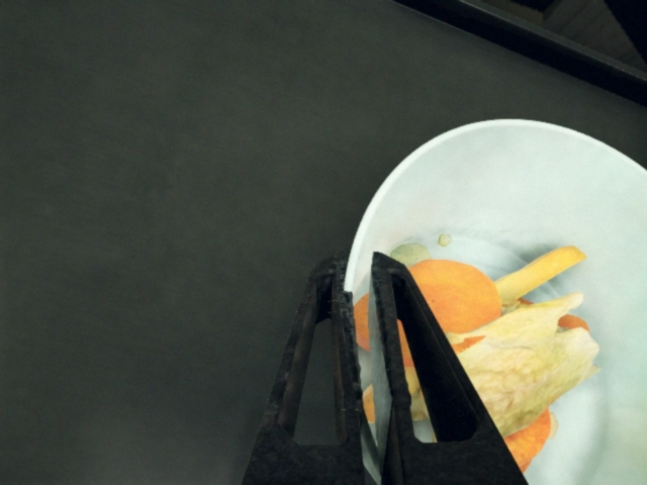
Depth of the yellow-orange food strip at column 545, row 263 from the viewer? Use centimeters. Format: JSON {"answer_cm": 16.7}
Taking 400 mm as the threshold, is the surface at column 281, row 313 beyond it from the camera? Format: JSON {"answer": false}
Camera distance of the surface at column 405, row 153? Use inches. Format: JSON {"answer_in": 8.0}
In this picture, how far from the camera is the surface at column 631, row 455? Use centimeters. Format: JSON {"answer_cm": 15.3}
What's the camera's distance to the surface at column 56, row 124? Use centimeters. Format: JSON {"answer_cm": 16.7}
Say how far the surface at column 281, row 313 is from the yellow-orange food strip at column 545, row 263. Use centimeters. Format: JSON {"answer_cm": 8.3}
